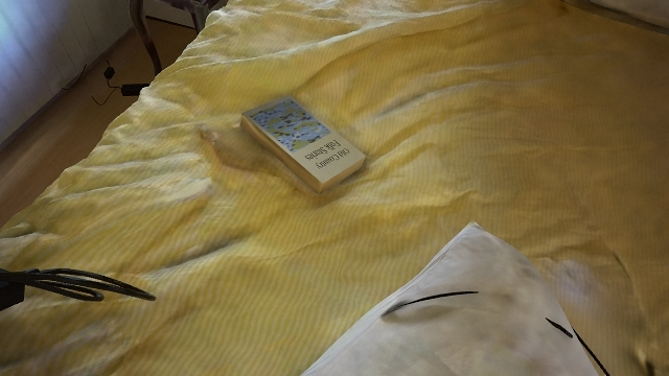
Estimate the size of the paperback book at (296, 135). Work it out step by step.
Physical span ≈ 20.4 cm
Edge pixels: (261, 104), (344, 177)
Apparent span = sqrt((344 - 261)^2 + (177 - 104)^2) = 111 px
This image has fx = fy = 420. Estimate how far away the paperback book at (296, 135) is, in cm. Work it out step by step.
Distance from the camera = focal length * physical span / apparent span = 420 * 20.4 / 111 = 77.2 cm
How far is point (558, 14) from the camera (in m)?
1.054
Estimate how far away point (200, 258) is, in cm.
58.1
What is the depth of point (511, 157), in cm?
74.8
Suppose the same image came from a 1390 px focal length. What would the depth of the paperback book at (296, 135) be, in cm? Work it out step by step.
Distance from the camera = focal length * physical span / apparent span = 1390 * 20.4 / 111 = 255.5 cm
